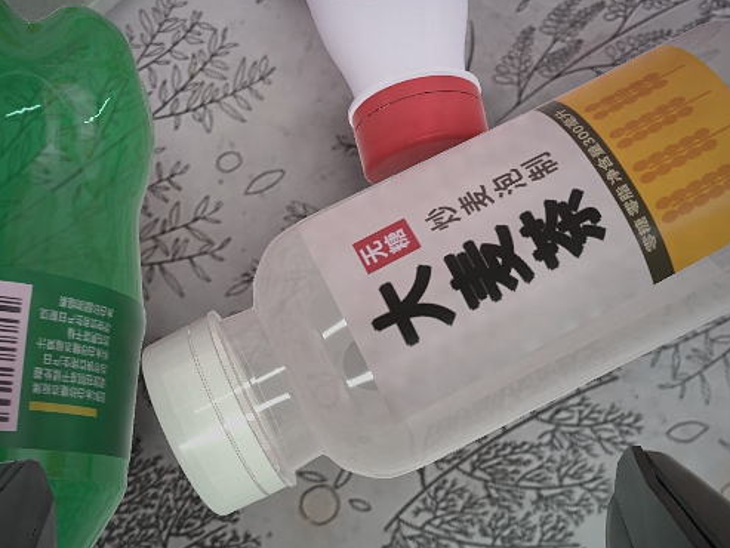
1. how far is it the point at (x=218, y=101) to the clear plastic bottle located at (x=439, y=338)
Answer in inches. No need to be exact. Answer in JSON.
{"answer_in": 4}
2. how far is it the point at (x=46, y=344) to the point at (x=443, y=233)
Answer in inches. No need to be exact. Answer in JSON.
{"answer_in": 3}
3. how far is it the point at (x=705, y=97) to the point at (x=176, y=237)
Answer in inches. No need to be exact. Answer in JSON.
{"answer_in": 5}
4. What's the camera's distance to the clear plastic bottle located at (x=439, y=338)? Answer in inches. No need to be exact. Answer in JSON.
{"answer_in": 7}
